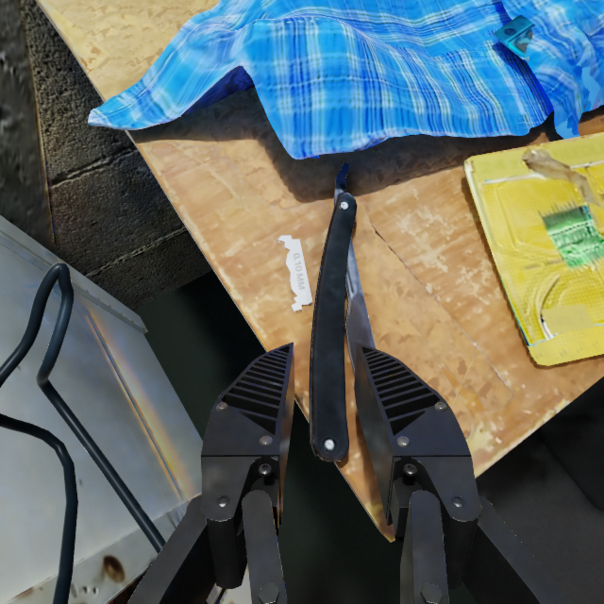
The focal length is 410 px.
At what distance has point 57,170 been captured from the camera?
466 mm

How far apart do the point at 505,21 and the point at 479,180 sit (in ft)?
0.419

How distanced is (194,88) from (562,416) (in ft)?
1.816

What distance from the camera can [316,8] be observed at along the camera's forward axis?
23.2 centimetres

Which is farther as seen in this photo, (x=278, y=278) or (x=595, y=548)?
(x=595, y=548)

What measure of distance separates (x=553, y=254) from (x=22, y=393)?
1.248 feet

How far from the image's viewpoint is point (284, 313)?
0.731ft

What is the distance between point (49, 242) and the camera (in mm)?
559

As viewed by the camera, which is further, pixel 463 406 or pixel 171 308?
pixel 171 308

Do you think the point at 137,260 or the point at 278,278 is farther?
the point at 137,260

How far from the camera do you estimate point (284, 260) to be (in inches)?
9.14

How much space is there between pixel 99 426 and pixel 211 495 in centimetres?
36.5

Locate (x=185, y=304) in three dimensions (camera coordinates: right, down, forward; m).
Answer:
(-0.244, 0.005, 0.864)

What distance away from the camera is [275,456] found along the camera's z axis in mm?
116

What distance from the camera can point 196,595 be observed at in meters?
0.100

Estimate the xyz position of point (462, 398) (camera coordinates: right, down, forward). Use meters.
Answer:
(0.081, 0.049, 0.209)

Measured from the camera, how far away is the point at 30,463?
0.282 meters
